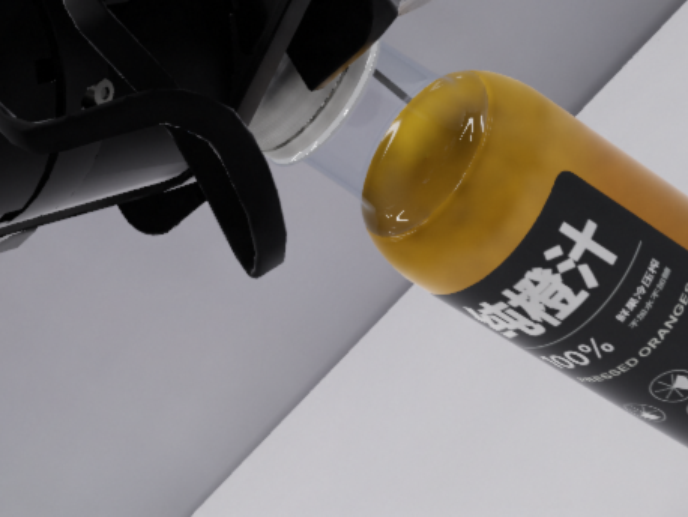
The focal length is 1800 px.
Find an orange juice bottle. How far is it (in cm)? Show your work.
Position in the image: (520, 181)
Edges: (534, 356), (659, 176)
Size in pixels = √((659 − 534)² + (356 − 176)²) = 219 px
True size ≈ 5.2 cm
Depth = focal length × true size ÷ size in pixels = 1800 × 5.2 ÷ 219 = 42.7 cm
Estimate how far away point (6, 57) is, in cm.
29.5
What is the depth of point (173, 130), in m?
0.302
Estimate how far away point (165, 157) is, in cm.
33.8
